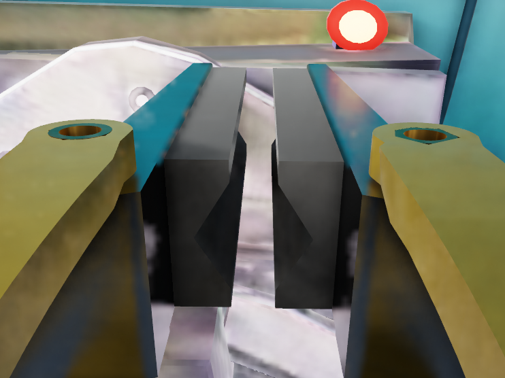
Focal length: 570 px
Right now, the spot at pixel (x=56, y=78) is 55 millimeters from the gripper tips.
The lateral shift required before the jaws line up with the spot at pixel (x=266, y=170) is 2 millimeters to the right.
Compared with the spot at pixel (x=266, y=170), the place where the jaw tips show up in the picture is higher.
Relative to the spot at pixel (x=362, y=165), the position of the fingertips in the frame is higher.
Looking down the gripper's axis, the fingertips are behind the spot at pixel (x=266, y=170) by 19 millimeters.
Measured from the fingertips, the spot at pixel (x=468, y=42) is 129 millimeters away.
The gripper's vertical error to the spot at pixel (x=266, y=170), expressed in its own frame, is 19 millimeters down.
